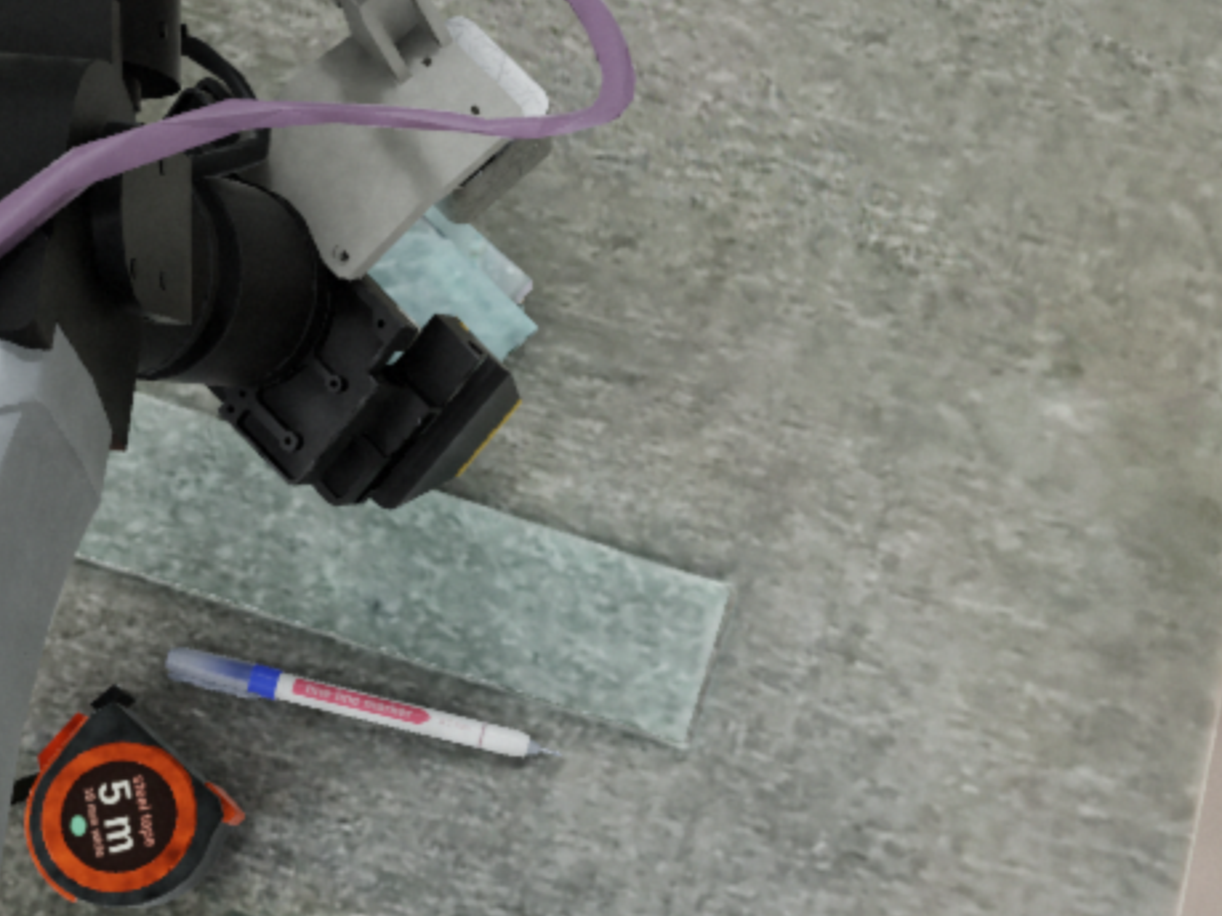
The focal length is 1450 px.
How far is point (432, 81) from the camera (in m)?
0.406
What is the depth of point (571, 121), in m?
0.270
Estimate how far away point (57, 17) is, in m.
0.300
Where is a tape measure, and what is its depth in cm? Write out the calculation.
Pixel: (105, 792)
Opposite edges: (47, 745), (188, 890)
Size in the image = sqrt((188 - 47)**2 + (890 - 745)**2) = 202 px
Real size ~ 7.1 cm
Distance from the camera = focal length * real size / size in the image = 1450 * 7.1 / 202 = 51.0 cm
